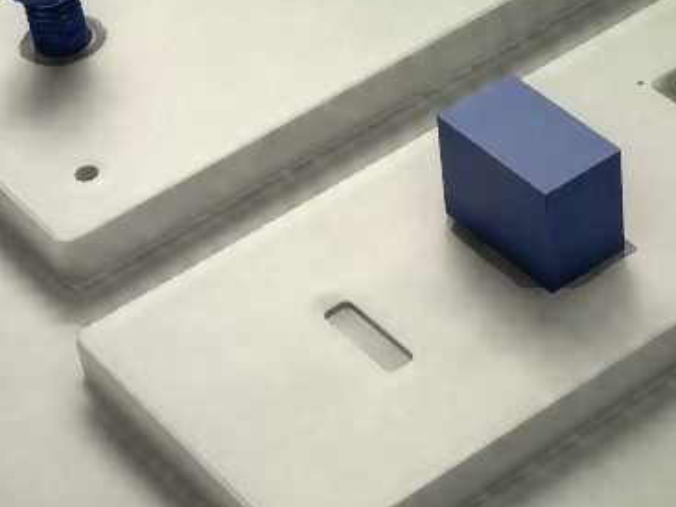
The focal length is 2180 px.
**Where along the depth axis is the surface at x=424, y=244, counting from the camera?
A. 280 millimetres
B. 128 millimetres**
A

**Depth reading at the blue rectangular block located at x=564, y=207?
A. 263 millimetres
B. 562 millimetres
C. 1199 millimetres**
A

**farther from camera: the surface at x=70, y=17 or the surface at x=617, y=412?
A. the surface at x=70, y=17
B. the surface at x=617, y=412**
A

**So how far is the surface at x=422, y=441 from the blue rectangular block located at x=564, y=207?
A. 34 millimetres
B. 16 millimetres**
A

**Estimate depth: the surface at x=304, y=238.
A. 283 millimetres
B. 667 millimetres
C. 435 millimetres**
A

